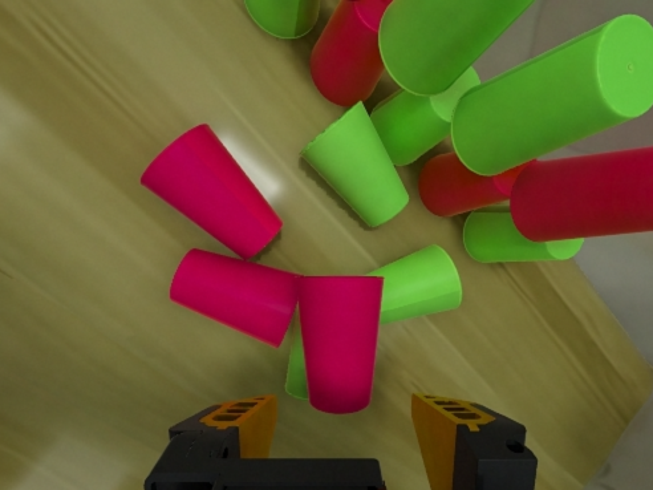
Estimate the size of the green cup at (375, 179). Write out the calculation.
True span: about 8.3 cm
Endpoints: (329, 126), (401, 209)
Span in pixels = sqrt((401 - 329)^2 + (209 - 126)^2) = 110 px
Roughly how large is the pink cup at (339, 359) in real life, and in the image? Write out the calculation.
True span: about 8.4 cm
Endpoints: (339, 276), (339, 413)
Span in pixels = 413 - 276 = 137 px
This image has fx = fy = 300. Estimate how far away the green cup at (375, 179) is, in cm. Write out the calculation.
Distance = focal length * true span / span in pixels = 300 * 8.3 / 110 = 22.6 cm
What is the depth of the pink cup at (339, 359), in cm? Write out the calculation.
Distance = focal length * true span / span in pixels = 300 * 8.4 / 137 = 18.4 cm
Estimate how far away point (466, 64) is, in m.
0.167
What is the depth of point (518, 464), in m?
0.100
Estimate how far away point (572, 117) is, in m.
0.141
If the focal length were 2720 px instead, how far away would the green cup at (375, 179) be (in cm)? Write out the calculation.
Distance = focal length * true span / span in pixels = 2720 * 8.3 / 110 = 205.2 cm
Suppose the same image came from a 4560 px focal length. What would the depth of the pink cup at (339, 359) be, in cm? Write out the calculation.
Distance = focal length * true span / span in pixels = 4560 * 8.4 / 137 = 279.6 cm
